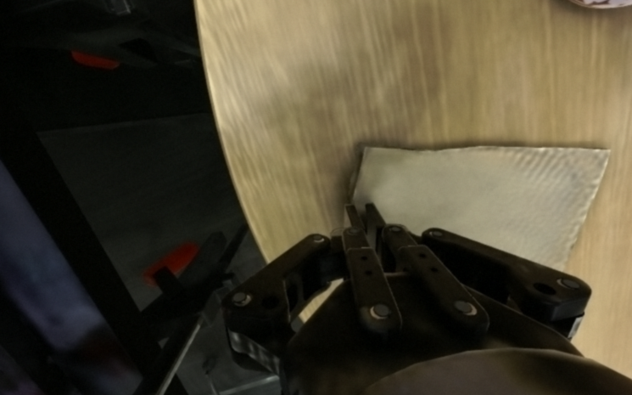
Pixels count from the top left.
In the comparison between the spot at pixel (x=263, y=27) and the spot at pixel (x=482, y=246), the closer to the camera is the spot at pixel (x=482, y=246).
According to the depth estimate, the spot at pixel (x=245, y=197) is 17.8cm from the camera.
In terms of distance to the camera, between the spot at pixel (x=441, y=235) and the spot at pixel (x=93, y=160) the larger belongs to the spot at pixel (x=93, y=160).
